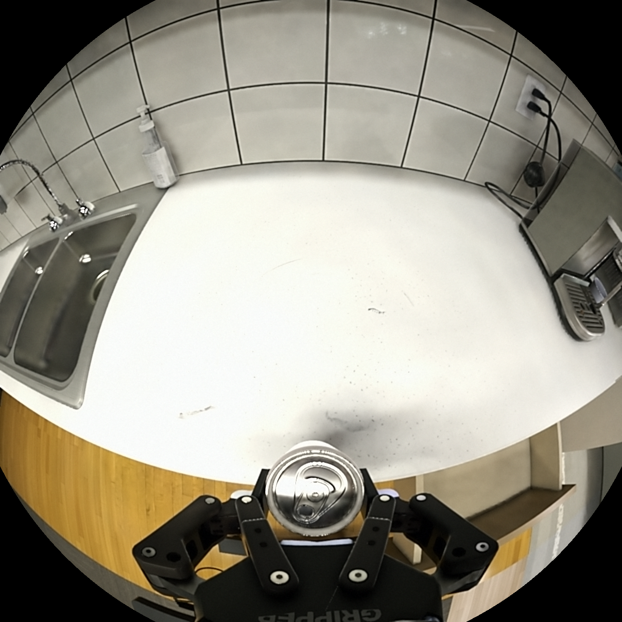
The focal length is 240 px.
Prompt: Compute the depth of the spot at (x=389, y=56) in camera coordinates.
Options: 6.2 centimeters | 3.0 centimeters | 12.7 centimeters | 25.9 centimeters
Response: 25.9 centimeters

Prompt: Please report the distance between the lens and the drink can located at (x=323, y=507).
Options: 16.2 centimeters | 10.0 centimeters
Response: 10.0 centimeters

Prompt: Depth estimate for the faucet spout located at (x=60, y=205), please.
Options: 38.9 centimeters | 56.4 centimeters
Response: 38.9 centimeters

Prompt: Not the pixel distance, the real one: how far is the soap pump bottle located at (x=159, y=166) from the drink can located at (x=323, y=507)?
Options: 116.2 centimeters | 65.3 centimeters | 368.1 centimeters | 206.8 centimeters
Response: 65.3 centimeters

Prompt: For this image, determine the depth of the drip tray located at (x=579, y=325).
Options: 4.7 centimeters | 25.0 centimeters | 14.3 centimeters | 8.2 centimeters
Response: 25.0 centimeters

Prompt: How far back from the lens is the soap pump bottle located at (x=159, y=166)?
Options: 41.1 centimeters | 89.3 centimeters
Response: 41.1 centimeters

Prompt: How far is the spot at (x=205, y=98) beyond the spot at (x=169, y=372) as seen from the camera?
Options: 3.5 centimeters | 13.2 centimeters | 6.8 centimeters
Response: 6.8 centimeters

